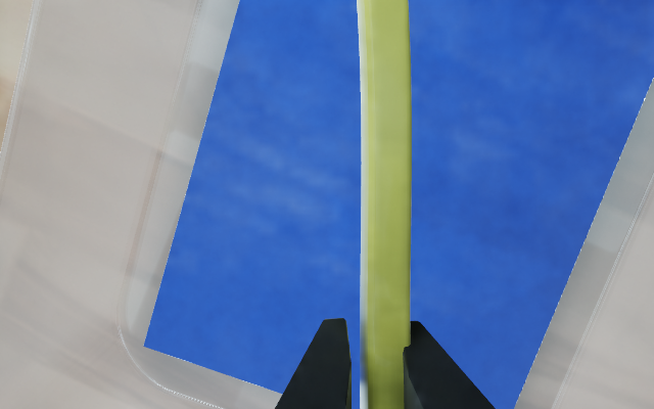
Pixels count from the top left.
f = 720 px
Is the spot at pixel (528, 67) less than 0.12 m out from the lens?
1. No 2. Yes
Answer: 1
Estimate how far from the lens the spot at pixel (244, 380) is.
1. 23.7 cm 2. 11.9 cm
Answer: 1
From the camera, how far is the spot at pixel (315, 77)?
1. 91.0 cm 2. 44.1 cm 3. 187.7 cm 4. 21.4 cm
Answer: 4
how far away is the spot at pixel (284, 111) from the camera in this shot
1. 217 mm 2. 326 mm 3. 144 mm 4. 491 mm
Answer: 1
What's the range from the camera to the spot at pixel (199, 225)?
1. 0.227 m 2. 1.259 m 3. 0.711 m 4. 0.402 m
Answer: 1
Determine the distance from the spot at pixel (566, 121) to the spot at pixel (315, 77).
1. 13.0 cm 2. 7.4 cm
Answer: 2
